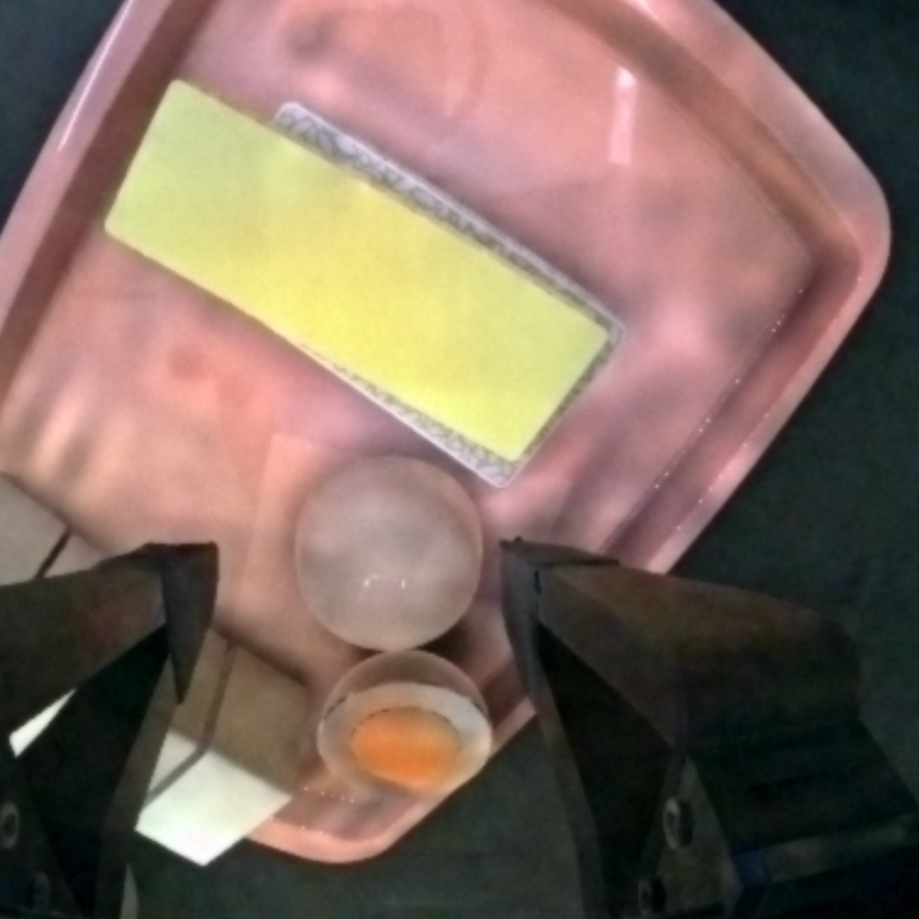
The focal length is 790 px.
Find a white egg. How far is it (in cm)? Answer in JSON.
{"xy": [391, 554], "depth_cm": 13.8}
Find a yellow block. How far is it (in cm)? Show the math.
Position in the image: (403, 327)
Opposite edges: (139, 148), (567, 393)
Span in pixels = √((567 − 139)² + (393 − 148)²) = 493 px
Actual span ≈ 7.4 cm
Depth = focal length × actual span ÷ span in pixels = 790 × 7.4 ÷ 493 = 11.9 cm
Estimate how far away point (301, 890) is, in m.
0.208
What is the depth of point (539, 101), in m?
0.139
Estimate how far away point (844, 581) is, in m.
0.172
